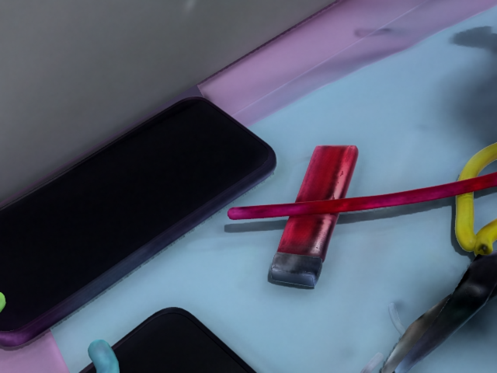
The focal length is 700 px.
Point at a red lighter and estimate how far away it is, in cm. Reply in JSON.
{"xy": [303, 245], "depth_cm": 31.8}
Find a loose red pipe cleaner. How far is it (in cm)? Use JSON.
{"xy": [382, 201], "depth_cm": 32.5}
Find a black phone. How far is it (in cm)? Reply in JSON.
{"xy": [146, 165], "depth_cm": 37.5}
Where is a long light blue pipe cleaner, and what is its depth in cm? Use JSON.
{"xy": [104, 355], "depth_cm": 23.5}
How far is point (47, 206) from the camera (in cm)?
36.2
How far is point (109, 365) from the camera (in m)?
0.23
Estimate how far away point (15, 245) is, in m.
0.34
